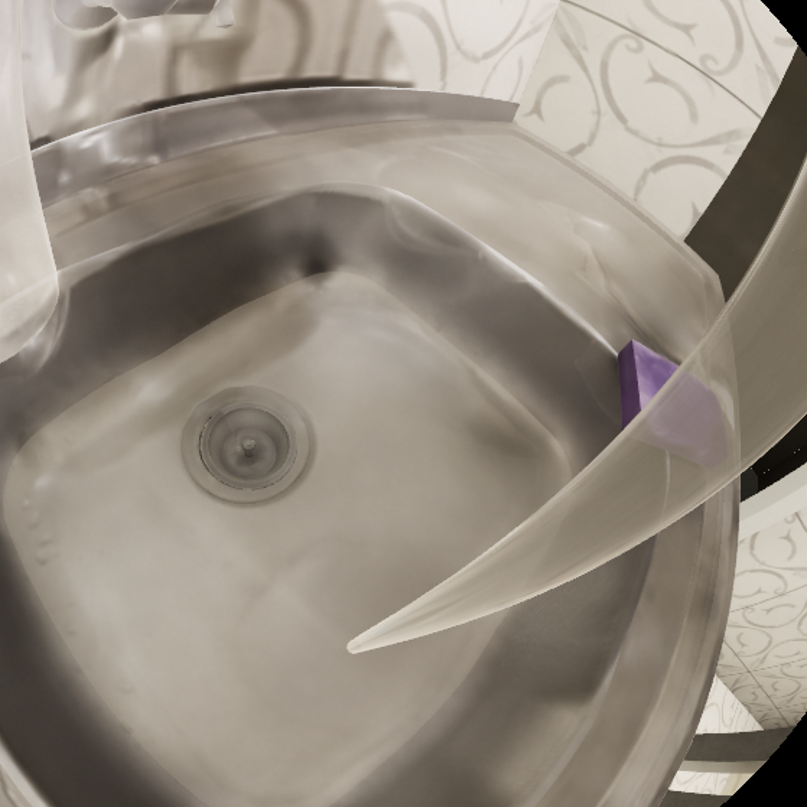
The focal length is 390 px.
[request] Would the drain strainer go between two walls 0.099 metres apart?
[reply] yep
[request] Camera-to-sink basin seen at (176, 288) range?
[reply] 0.259 metres
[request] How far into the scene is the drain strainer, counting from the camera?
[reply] 0.296 metres
